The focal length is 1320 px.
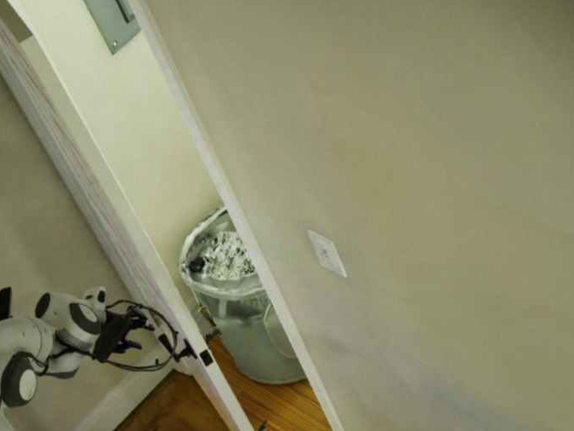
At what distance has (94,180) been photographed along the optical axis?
3216mm

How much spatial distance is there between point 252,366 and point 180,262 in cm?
44.9

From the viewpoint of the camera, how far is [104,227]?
417.5cm

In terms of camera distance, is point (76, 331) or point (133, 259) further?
point (133, 259)

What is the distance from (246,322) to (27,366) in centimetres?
153.6

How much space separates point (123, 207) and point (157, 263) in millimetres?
211

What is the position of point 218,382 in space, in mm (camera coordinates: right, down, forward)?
(-187, 452, 3598)

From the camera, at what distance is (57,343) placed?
3.274 m

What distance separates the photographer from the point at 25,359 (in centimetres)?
301.5

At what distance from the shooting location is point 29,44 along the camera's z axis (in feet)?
9.062

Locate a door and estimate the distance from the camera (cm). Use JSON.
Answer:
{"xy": [135, 238], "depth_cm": 318.4}

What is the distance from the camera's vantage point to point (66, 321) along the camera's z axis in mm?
3270

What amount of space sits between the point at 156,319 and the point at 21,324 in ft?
4.891

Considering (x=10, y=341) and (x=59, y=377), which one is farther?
(x=59, y=377)

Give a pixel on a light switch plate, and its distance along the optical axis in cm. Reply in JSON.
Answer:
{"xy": [319, 244], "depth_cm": 306.3}

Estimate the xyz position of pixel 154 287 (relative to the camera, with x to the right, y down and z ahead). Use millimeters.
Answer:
(-353, 191, 3519)

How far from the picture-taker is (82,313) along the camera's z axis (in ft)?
10.759

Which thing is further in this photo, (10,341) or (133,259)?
(133,259)

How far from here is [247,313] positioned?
4.352 m
